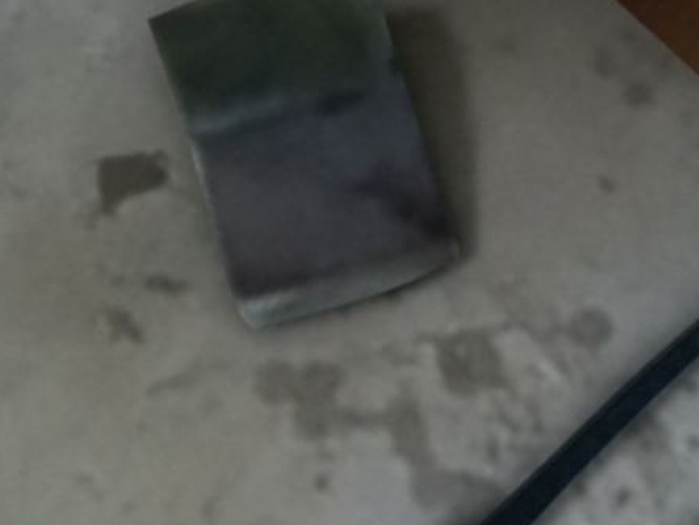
estimated 3D distance, the surface at (662, 112) to the surface at (131, 376): 10.6 inches
estimated 3D distance, the surface at (594, 150) to the surface at (585, 208): 1.1 inches
estimated 3D distance, the surface at (668, 156) to the surface at (131, 280): 9.9 inches
the surface at (668, 156) depth value: 10.9 inches
distance from camera to the surface at (228, 393): 9.6 inches
depth of the surface at (662, 112): 11.0 inches
the surface at (131, 376) camera depth: 9.6 inches
